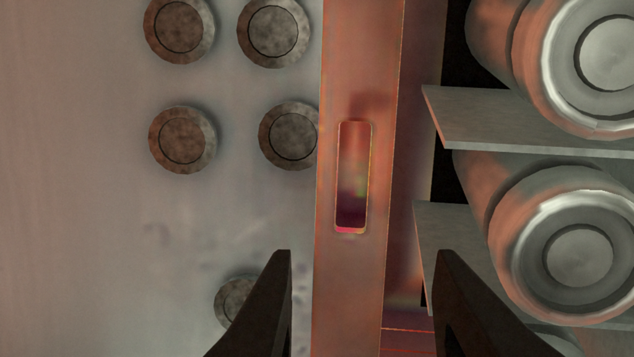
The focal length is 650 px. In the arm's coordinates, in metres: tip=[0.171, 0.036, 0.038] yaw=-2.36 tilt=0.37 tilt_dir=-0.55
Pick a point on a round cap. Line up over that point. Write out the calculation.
Round cap: pixel (189, 38)
Spot straight below the gripper: (364, 253)
Gap right in the image ≈ -0.060 m
Gap up in the image ≈ 0.041 m
Image right, in the arm's axes = (cos(yaw), sin(yaw)) = (cos(-2.36), sin(-2.36)) = (-0.710, -0.704)
Image up, in the arm's axes = (-sin(yaw), cos(yaw)) = (0.704, -0.710)
Move = gap right × image right + gap up × image up = -0.060 × (-0.710, -0.704) + 0.041 × (0.704, -0.710) = (0.071, 0.013) m
Target = tip + move = (0.171, 0.036) + (0.071, 0.013) = (0.242, 0.049) m
Distance to move = √(0.071² + 0.013²) = 0.072 m
Lined up already (within 0.02 m)? 0.072 ≥ 0.02, so no
